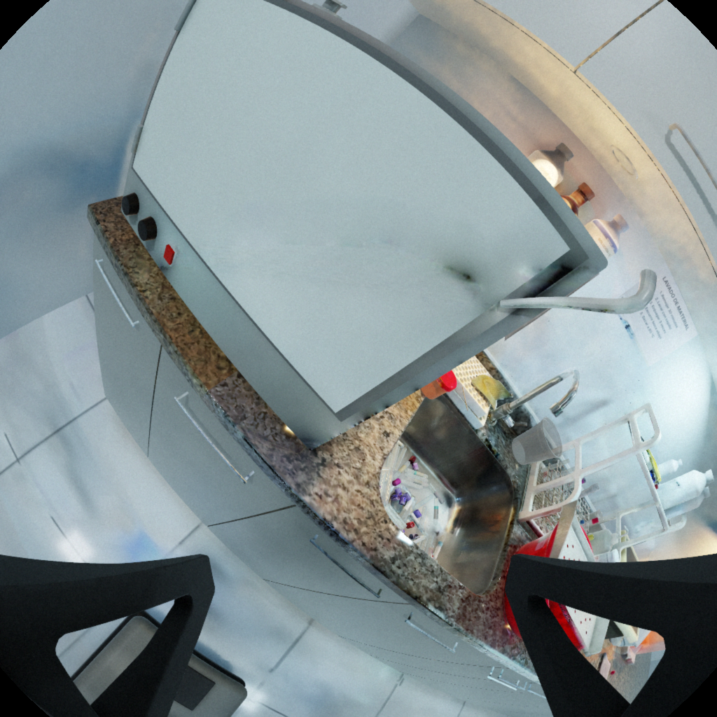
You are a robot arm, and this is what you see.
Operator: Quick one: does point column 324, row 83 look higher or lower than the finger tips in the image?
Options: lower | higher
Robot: higher
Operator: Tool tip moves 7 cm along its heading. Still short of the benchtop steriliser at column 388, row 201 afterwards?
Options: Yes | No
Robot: Yes
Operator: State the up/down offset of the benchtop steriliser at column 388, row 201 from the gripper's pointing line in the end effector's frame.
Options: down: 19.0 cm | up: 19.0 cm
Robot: up: 19.0 cm
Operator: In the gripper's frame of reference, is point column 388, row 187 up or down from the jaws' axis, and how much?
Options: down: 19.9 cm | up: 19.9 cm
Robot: up: 19.9 cm
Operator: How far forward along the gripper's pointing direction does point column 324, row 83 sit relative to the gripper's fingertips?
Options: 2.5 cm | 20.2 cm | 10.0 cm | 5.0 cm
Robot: 10.0 cm
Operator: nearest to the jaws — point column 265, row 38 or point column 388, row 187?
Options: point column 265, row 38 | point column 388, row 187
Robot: point column 388, row 187
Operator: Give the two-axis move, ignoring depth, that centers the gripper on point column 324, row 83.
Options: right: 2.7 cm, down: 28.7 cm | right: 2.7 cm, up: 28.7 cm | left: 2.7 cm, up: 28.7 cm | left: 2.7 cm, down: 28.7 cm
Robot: left: 2.7 cm, up: 28.7 cm
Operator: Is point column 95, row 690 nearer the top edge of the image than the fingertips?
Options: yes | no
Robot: no
